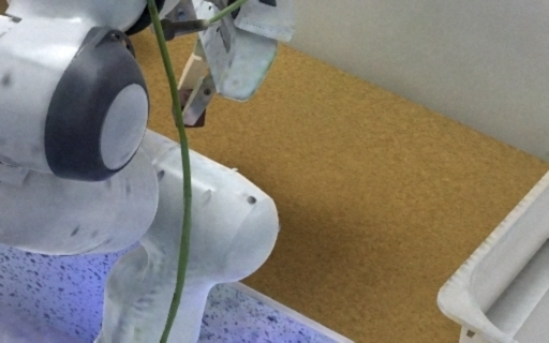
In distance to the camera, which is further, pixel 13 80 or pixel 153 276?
pixel 153 276

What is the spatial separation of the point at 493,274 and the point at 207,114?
1.550 feet

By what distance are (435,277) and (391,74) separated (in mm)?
390

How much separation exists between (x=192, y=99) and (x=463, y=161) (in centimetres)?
42.9

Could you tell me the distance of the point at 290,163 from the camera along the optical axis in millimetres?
1693

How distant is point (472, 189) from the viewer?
1.70 meters

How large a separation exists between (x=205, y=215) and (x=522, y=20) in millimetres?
623

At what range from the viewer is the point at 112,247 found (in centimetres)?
117.6

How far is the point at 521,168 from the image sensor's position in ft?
5.74

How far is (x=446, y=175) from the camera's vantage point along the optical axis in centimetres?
171.7

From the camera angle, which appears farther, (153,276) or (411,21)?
(411,21)

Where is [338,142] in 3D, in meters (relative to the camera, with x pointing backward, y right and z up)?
(-1.745, 0.084, 0.039)

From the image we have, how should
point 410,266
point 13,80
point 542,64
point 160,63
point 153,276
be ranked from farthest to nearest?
1. point 160,63
2. point 542,64
3. point 410,266
4. point 153,276
5. point 13,80

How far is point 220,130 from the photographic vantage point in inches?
68.16

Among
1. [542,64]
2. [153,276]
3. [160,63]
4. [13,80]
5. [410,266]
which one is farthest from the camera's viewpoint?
[160,63]

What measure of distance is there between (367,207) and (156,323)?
37.7cm

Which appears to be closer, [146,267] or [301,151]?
[146,267]

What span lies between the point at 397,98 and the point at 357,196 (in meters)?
0.24

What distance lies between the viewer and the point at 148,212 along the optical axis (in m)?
1.19

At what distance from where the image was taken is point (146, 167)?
1192 mm

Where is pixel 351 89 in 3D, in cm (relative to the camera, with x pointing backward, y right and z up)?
(-184.9, 10.8, 11.5)

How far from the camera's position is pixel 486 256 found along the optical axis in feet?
4.72

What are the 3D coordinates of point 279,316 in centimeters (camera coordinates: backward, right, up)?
(-147.7, 0.5, -16.3)
